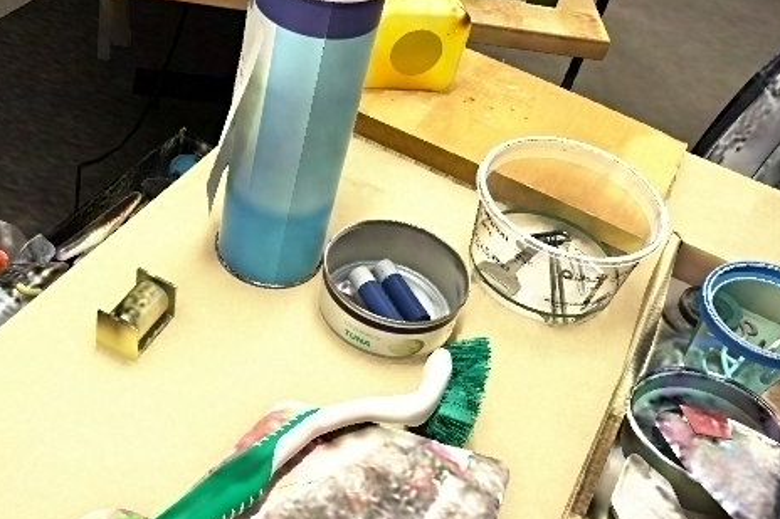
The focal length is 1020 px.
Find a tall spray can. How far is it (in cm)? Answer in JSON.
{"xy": [316, 62], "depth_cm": 50.7}
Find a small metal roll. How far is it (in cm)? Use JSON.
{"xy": [125, 338], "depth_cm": 54.7}
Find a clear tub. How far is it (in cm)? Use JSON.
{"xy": [538, 177], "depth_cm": 66.8}
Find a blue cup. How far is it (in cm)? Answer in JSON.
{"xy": [738, 304], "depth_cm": 60.5}
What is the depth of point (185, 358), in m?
0.565
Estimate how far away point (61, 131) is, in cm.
214.1
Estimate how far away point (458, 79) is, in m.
0.774
